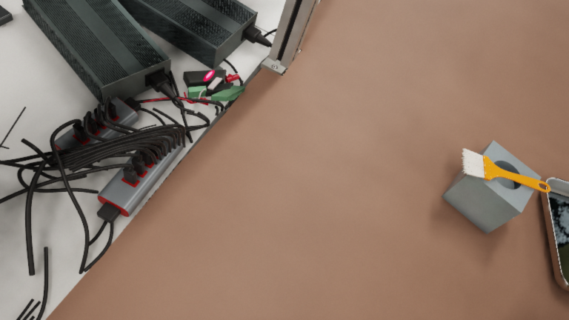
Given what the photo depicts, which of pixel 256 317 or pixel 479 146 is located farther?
pixel 479 146

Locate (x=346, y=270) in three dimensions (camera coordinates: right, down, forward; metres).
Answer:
(0.085, 0.152, 0.598)

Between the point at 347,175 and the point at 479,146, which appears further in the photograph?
the point at 479,146

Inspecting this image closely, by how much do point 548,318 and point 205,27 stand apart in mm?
690

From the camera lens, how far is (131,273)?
52.8 centimetres

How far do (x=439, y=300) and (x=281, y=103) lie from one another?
38.6 cm

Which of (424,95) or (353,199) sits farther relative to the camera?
(424,95)

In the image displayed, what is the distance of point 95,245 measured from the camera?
0.537 metres

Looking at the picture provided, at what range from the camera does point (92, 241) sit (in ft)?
1.739

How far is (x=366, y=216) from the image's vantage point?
65.2 centimetres

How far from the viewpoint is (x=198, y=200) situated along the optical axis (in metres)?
0.600

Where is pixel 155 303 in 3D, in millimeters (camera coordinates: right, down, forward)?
(-153, 171, 517)

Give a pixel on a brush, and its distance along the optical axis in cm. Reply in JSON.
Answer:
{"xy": [486, 168], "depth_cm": 64.2}

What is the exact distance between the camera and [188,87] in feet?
2.233

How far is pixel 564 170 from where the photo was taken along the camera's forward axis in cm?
80.9

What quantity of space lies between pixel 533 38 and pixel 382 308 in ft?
2.622

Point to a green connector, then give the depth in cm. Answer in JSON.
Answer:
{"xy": [198, 86], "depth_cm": 69.5}

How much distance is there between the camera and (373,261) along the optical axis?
0.616 m

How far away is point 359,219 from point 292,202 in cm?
10.5
